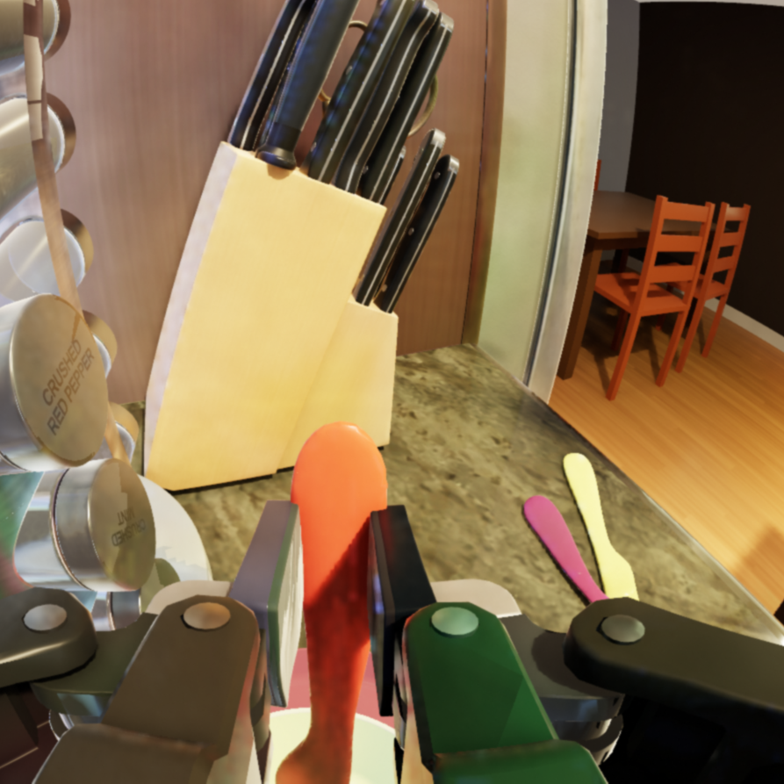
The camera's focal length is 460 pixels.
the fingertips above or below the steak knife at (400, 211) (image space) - Below
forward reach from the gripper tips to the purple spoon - 16.2 cm
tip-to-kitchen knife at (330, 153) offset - Left 0.7 cm, up 13.0 cm, forward 14.8 cm
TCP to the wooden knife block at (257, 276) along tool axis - 16.0 cm
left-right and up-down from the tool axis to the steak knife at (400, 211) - Right 3.2 cm, up 10.5 cm
